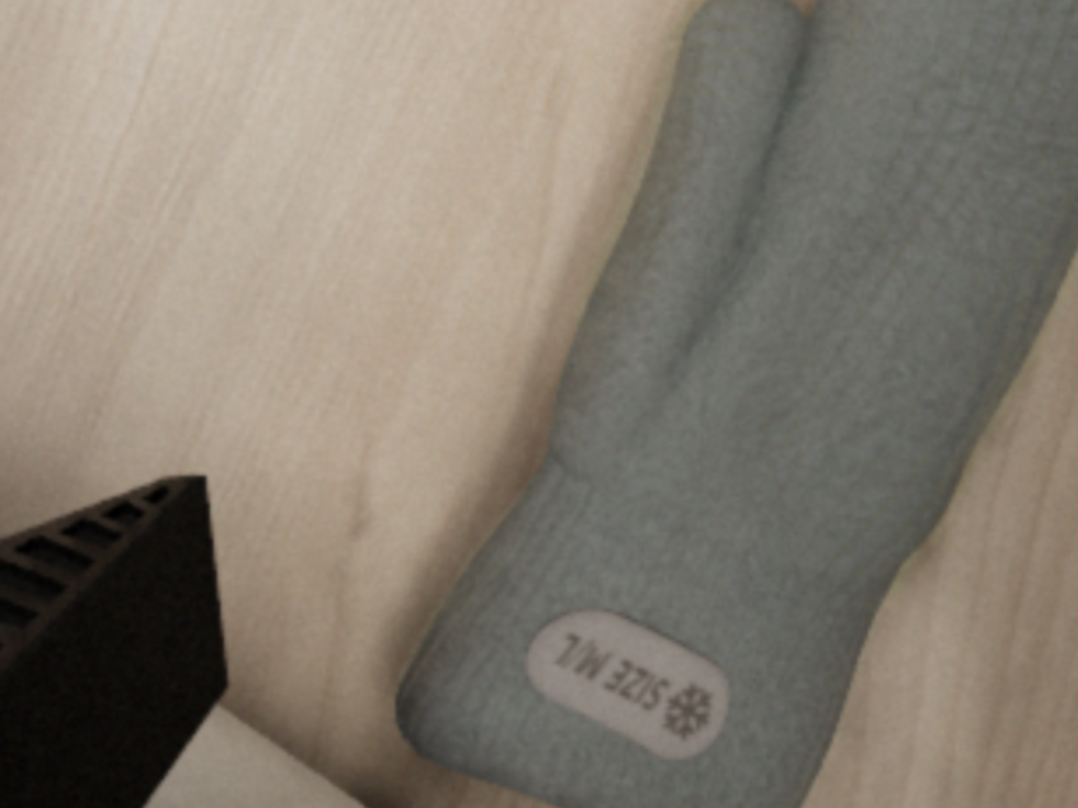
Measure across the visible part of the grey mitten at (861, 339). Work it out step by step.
True size ≈ 8.8 cm
Edges: (612, 215), (1011, 414)
Size in pixels = √((1011 - 612)² + (414 - 215)²) = 446 px
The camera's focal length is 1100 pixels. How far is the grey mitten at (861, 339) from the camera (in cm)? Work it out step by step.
Depth = focal length × true size / size in pixels = 1100 × 8.8 / 446 = 21.7 cm
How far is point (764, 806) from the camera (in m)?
0.209
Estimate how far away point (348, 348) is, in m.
0.229
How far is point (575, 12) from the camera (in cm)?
23.6
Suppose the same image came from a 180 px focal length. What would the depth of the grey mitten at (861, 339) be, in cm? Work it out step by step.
Depth = focal length × true size / size in pixels = 180 × 8.8 / 446 = 3.6 cm
